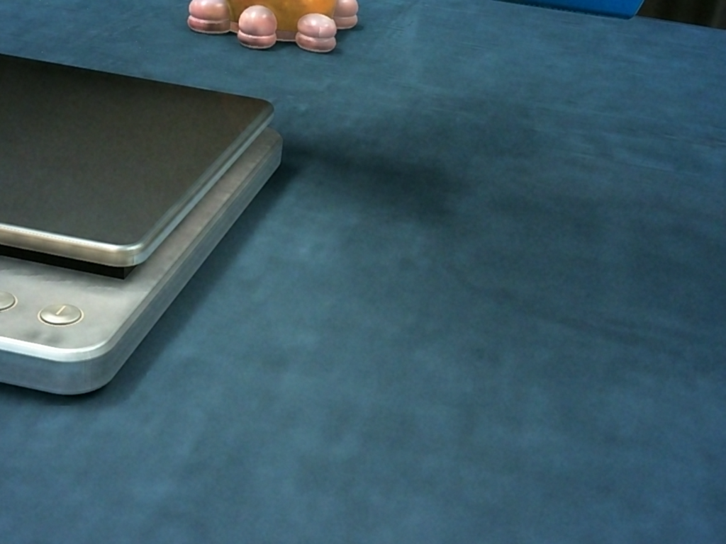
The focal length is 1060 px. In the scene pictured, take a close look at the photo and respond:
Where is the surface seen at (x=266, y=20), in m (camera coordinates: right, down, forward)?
(-0.034, -0.090, 0.378)

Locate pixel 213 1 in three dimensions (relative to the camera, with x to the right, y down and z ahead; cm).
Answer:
(-5.5, -9.9, 38.9)

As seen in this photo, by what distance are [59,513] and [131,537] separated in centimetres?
1.2

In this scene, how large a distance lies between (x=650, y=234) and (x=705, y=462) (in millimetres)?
98

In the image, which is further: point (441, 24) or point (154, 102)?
point (441, 24)

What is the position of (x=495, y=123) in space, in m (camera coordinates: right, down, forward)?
(0.042, -0.047, 0.337)

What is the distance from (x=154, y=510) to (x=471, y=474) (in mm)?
50

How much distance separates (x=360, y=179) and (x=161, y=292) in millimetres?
95

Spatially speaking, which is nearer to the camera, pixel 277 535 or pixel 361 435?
pixel 277 535

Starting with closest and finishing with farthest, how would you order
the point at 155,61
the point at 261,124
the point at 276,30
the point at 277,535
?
the point at 277,535, the point at 261,124, the point at 155,61, the point at 276,30

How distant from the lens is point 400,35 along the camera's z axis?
424mm

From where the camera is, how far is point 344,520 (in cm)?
15.7

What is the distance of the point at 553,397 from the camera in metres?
0.195

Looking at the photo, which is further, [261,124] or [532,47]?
[532,47]

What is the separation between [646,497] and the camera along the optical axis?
0.562ft

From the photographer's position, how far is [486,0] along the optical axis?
50.5 cm

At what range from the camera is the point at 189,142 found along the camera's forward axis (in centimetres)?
23.9

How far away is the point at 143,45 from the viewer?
1.209ft

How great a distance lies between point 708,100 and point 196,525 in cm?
30.0

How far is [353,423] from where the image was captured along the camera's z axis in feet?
0.591

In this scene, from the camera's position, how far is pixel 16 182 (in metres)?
0.208

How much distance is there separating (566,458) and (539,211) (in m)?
0.108

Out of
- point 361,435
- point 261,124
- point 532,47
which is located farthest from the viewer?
point 532,47
